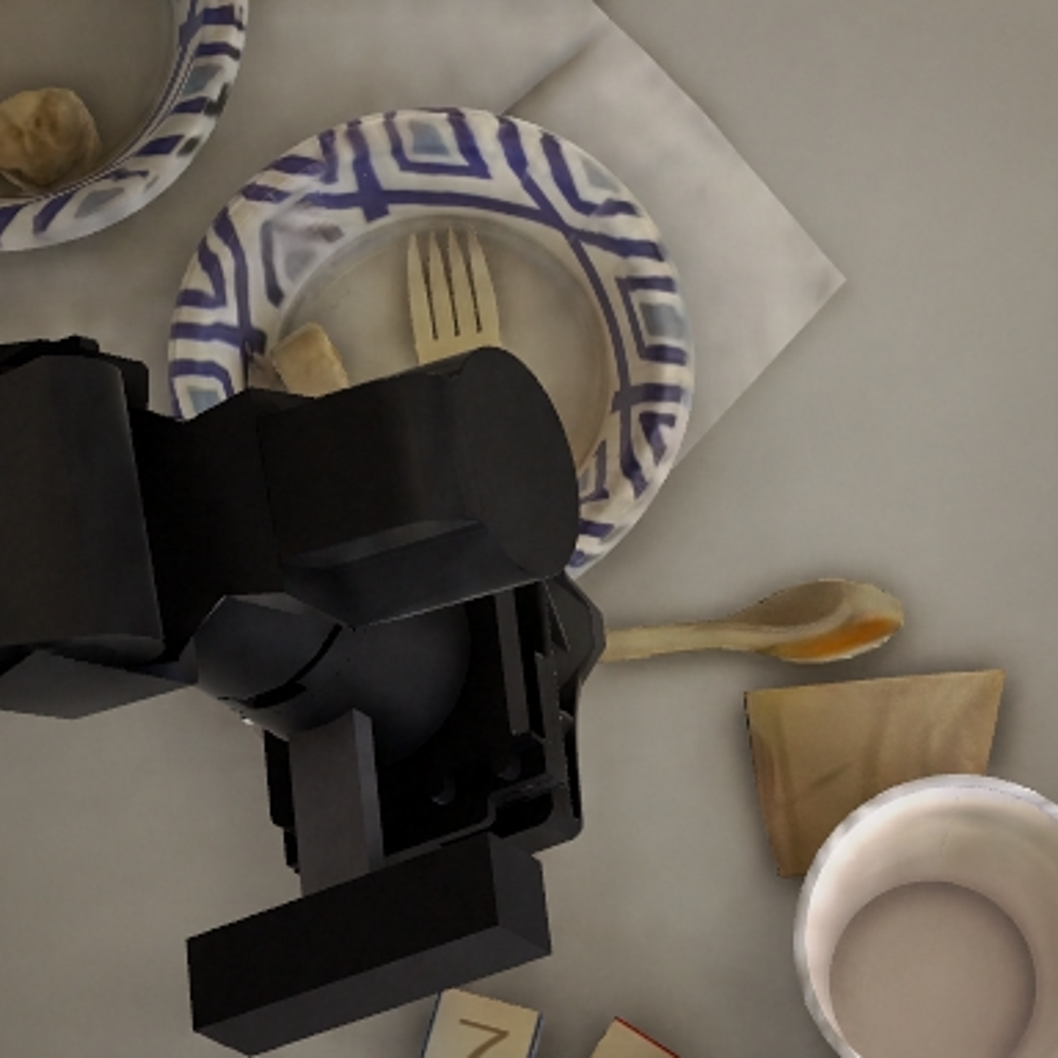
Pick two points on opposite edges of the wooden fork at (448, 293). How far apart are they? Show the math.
Real size: about 2.5 cm
Opposite edges: (411, 300), (492, 286)
Apparent size = sqrt((492 - 411)^2 + (300 - 286)^2) = 82 px
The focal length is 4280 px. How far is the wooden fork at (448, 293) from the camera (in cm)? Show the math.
Distance from the camera = focal length * real size / apparent size = 4280 * 2.5 / 82 = 130.5 cm
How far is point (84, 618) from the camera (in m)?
0.961
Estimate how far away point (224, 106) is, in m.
1.302
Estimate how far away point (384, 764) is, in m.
1.103
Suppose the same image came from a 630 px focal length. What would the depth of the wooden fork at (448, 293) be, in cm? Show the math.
Distance from the camera = focal length * real size / apparent size = 630 * 2.5 / 82 = 19.2 cm
